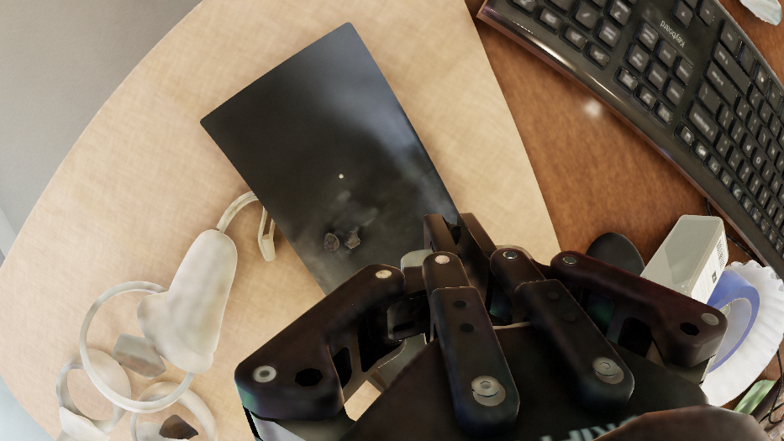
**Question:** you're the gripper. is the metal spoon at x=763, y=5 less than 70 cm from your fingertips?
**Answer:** Yes.

